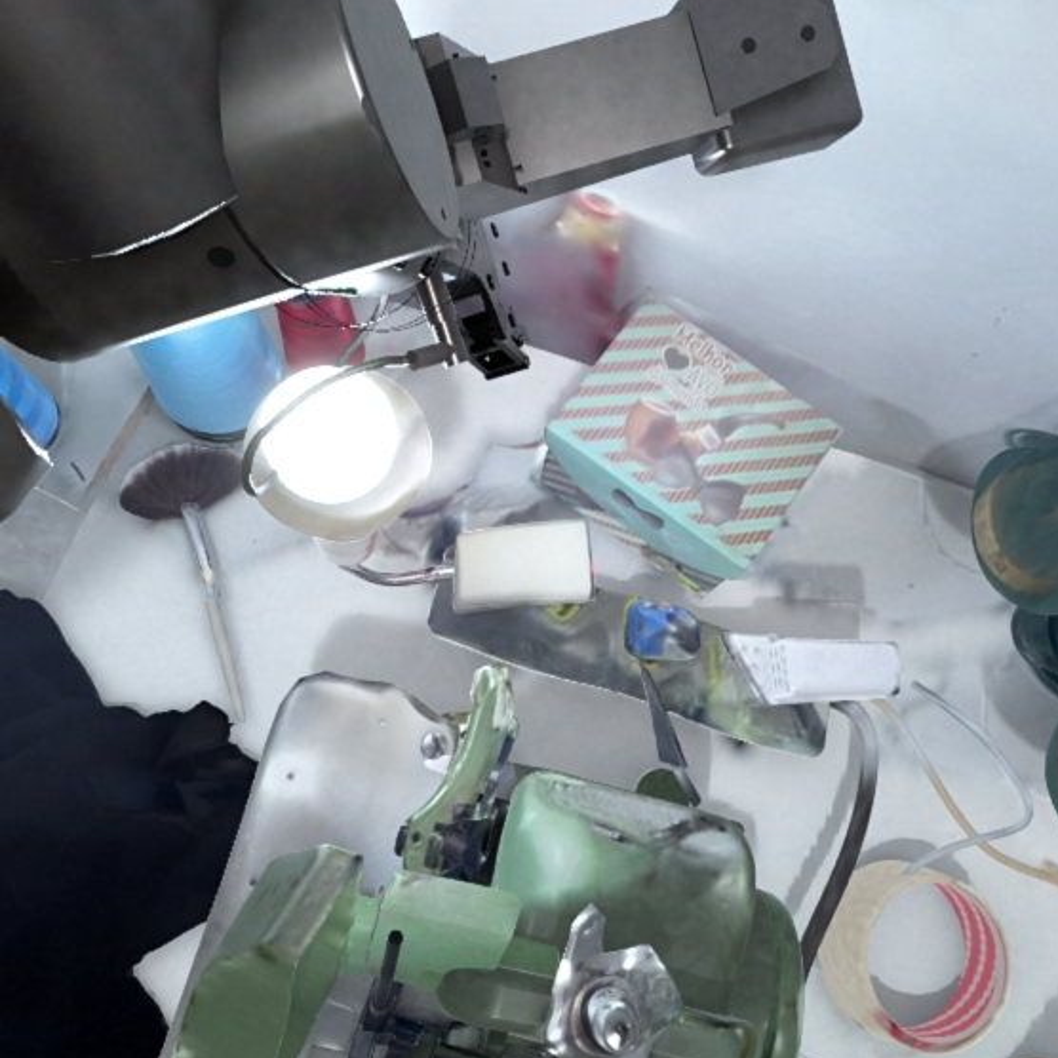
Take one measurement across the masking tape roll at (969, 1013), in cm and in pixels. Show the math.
Real span ≈ 9.0 cm
Edges: (884, 1040), (953, 879)
Span in pixels = √((953 - 884)² + (1040 - 879)²) = 175 px
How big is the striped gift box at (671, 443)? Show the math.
Real span ≈ 12.9 cm
Edges: (582, 381), (780, 519)
Span in pixels = √((780 - 582)² + (519 - 381)²) = 241 px
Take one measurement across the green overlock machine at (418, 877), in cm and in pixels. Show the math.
Real span ≈ 22.8 cm
Edges: (223, 877), (755, 877)
Span in pixels = 755 - 223 = 532 px
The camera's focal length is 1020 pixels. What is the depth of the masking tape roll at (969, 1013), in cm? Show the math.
Depth = focal length · real span / span in pixels = 1020 · 9.0 / 175 = 52.5 cm
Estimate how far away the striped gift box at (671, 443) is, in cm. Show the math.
Depth = focal length · real span / span in pixels = 1020 · 12.9 / 241 = 54.6 cm
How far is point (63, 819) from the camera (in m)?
0.536
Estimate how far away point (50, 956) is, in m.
0.518
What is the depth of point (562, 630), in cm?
57.1
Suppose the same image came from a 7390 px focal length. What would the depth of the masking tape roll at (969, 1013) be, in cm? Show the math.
Depth = focal length · real span / span in pixels = 7390 · 9.0 / 175 = 380.1 cm
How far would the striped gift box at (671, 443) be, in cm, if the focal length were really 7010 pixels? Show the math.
Depth = focal length · real span / span in pixels = 7010 · 12.9 / 241 = 375.2 cm
